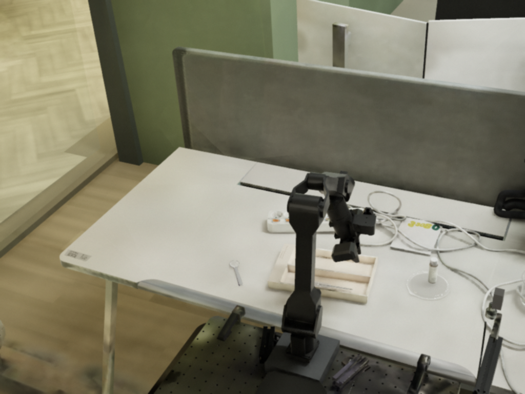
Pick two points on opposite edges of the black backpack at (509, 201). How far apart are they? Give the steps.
Physical size ≈ 9.0 cm
Edges: (509, 189), (509, 218)
Size in the image = 218 − 189 = 29 px
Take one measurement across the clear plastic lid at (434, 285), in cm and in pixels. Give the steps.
Physical size ≈ 12.0 cm
Edges: (407, 280), (450, 289)
Size in the image = √((450 − 407)² + (289 − 280)²) = 44 px
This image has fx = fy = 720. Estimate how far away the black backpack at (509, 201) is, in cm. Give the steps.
Distance = focal length × physical size ÷ size in the image = 720 × 9.0 ÷ 29 = 223.4 cm
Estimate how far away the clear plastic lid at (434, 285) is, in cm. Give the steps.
Distance = focal length × physical size ÷ size in the image = 720 × 12.0 ÷ 44 = 196.4 cm
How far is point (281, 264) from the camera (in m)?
2.093
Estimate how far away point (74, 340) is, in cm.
294.8
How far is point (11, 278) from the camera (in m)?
3.310
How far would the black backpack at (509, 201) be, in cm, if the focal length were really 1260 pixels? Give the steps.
Distance = focal length × physical size ÷ size in the image = 1260 × 9.0 ÷ 29 = 391.0 cm
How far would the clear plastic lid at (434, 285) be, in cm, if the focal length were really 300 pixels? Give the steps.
Distance = focal length × physical size ÷ size in the image = 300 × 12.0 ÷ 44 = 81.8 cm
